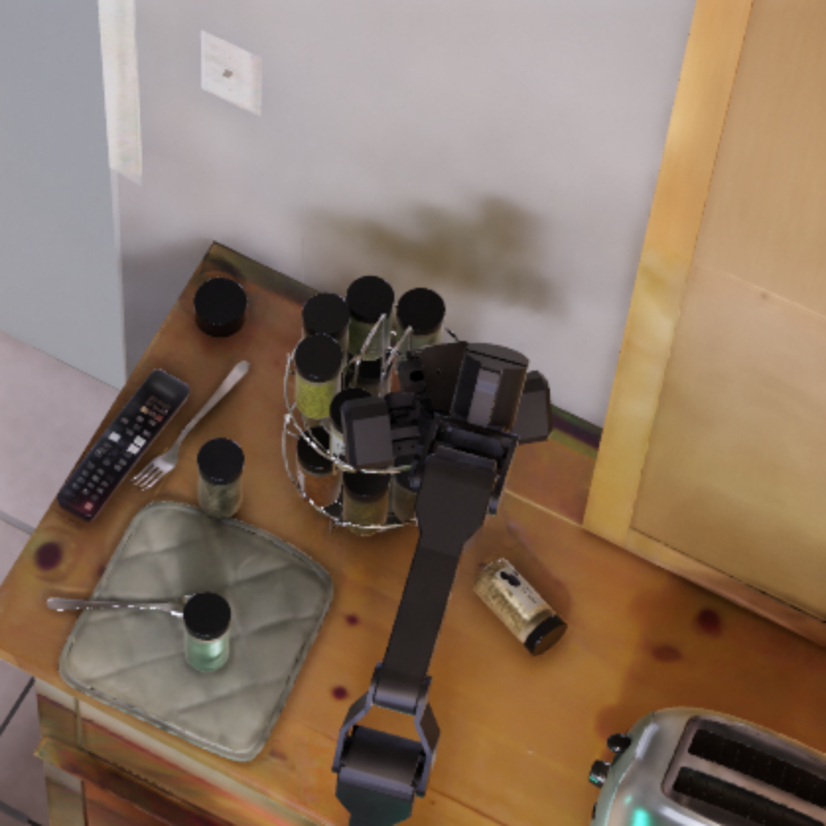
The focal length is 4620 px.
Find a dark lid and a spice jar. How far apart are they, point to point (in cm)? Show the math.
Dark lid: pixel (229, 312), depth ≈ 449.0 cm
Spice jar: pixel (507, 596), depth ≈ 433.7 cm
Offset across the image ≈ 37.3 cm
Depth offset = 449.0 - 433.7 = 15.3 cm
Total distance = sqrt(offset across the image^2 + depth offset^2) = sqrt(37.3^2 + 15.3^2) = 40.3 cm
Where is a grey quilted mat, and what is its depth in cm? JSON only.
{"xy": [284, 590], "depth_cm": 438.5}
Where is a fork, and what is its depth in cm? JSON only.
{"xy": [168, 464], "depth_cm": 444.9}
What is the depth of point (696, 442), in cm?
418.3
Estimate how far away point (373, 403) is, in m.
4.117
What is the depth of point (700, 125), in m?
3.783
